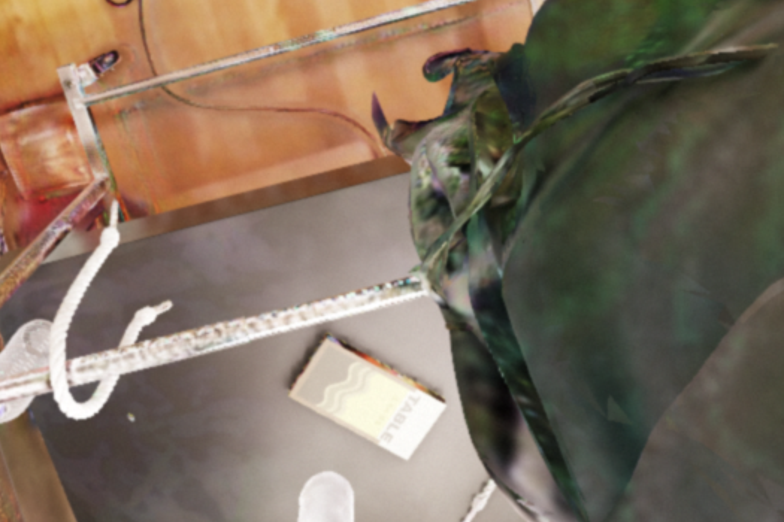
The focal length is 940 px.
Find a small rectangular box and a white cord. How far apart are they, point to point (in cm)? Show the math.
Small rectangular box: at (330, 381), depth ≈ 117.2 cm
White cord: at (54, 360), depth ≈ 71.8 cm
Gap across the image ≈ 21.4 cm
Depth gap = 117.2 − 71.8 = 45.4 cm
Distance = √(gap across the image² + depth gap²) = √(21.4² + 45.4²) = 50.2 cm
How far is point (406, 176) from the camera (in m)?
1.109
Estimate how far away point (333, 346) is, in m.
1.157
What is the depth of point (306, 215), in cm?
112.2
